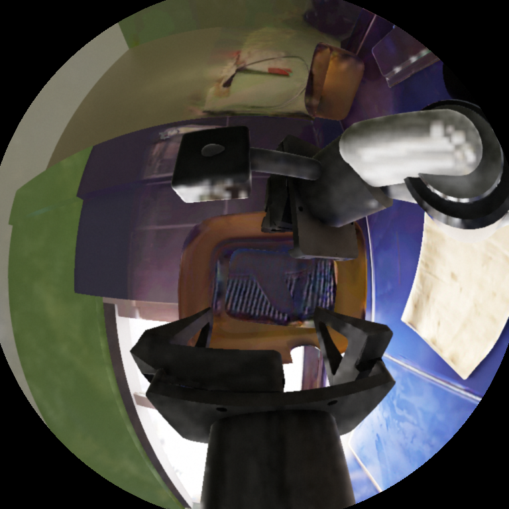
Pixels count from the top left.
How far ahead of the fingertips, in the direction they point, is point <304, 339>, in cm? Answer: 3.9 centimeters in the pointing direction.
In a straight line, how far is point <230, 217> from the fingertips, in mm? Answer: 101 millimeters in a straight line.
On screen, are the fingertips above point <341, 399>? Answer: Yes.
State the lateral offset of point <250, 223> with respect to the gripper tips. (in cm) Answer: 1.3 centimeters to the left or so.
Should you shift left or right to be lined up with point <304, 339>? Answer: Hmm, right.
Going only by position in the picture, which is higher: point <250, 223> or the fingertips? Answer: In the picture, point <250, 223> appears higher than the fingertips.
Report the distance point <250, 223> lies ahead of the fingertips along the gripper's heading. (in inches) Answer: Approx. 3.1 inches.
